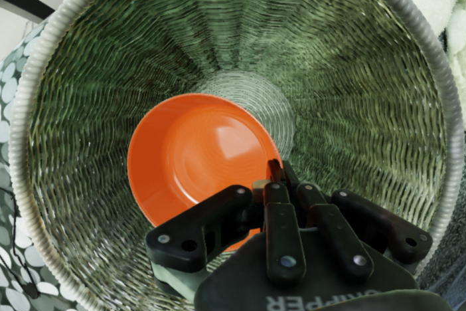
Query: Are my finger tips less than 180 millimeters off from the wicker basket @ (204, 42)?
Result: Yes.
